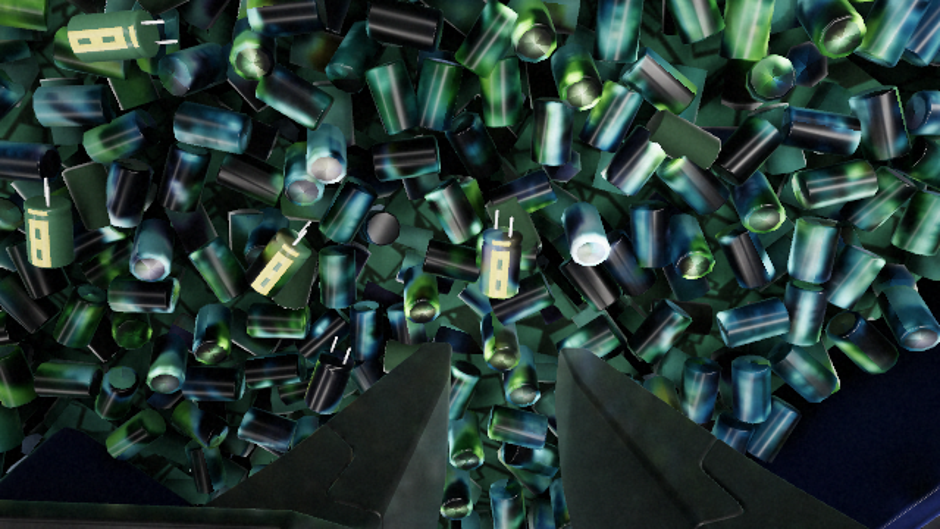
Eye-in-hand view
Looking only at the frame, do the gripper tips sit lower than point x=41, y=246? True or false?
true
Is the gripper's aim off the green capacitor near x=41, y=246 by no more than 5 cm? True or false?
false
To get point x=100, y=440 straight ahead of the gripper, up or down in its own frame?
down
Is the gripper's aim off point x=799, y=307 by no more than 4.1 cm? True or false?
false
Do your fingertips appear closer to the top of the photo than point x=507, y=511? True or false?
true
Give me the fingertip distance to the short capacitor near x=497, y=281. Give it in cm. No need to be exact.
approximately 3 cm
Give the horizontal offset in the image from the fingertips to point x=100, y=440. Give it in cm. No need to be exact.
left by 11 cm
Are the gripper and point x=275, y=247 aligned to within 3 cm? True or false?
false
